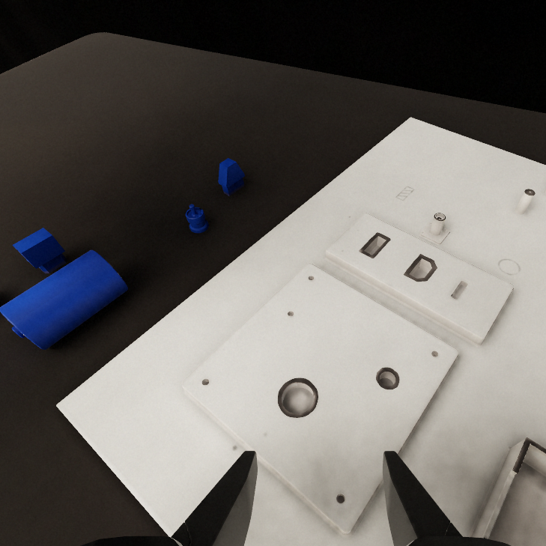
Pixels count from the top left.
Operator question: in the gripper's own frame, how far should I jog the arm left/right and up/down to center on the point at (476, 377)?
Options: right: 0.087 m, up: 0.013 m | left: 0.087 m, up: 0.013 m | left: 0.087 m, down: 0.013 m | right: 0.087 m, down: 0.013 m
right: 0.087 m, down: 0.013 m
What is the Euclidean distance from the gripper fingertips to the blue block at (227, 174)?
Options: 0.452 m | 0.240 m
0.240 m
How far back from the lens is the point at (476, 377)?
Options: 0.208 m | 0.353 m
0.208 m
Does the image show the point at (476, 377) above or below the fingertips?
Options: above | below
above
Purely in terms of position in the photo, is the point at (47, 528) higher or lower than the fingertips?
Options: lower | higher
lower
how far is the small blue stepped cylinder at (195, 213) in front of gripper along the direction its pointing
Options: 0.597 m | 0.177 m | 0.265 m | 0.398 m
0.177 m
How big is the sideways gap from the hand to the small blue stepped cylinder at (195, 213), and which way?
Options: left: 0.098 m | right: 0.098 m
left: 0.098 m
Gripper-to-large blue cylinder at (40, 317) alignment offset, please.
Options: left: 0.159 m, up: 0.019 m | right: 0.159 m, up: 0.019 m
left: 0.159 m, up: 0.019 m
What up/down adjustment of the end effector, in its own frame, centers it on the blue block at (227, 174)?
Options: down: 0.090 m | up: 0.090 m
up: 0.090 m
